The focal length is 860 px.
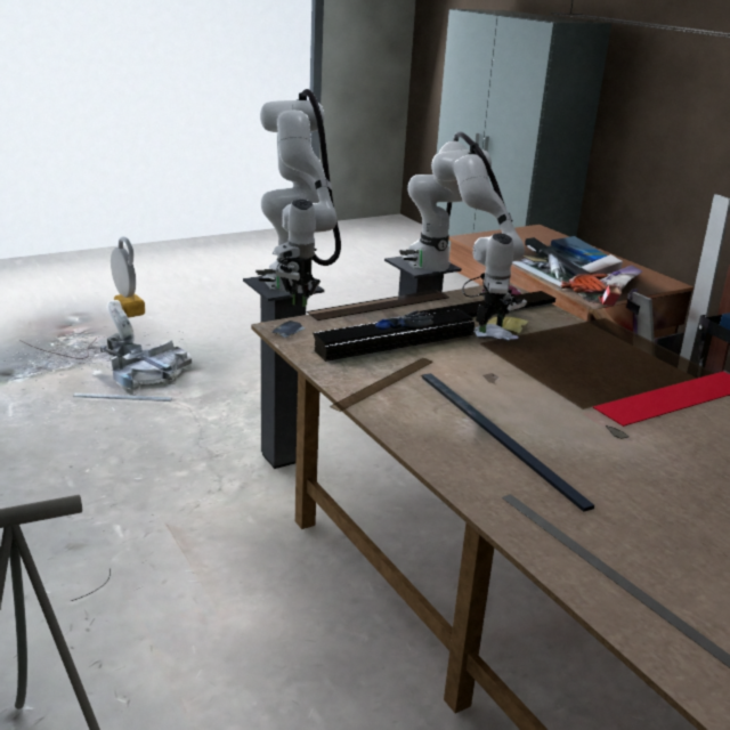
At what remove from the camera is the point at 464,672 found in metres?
2.436

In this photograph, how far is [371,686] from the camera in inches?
101.41

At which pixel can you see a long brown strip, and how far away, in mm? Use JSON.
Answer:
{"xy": [338, 407], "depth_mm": 2490}

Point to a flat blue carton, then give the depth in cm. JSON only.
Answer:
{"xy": [592, 253], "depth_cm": 423.5}

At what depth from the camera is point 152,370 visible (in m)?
4.242

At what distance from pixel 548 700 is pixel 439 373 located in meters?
1.042

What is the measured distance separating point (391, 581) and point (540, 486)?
2.489ft

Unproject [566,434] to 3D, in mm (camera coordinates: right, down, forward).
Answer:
(572, 196, 2433)

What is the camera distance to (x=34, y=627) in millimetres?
2719

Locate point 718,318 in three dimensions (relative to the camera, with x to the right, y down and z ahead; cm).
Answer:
(147.3, -19.3, 357.0)

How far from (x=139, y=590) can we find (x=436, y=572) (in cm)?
103.4

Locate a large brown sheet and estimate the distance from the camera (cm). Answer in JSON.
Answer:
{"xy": [582, 359], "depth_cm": 288.6}

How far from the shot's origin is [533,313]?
326.6 centimetres

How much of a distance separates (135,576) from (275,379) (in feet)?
3.054

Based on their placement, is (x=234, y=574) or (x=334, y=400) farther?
(x=234, y=574)

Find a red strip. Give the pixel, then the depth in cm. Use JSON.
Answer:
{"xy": [653, 402], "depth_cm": 263.3}

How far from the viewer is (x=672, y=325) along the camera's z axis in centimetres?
399.2

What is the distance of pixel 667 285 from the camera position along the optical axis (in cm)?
395.4

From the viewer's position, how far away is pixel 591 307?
3665mm

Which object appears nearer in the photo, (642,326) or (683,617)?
(683,617)

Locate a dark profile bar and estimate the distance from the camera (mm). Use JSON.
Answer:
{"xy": [567, 487], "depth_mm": 2159}

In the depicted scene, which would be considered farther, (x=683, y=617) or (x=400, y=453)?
(x=400, y=453)
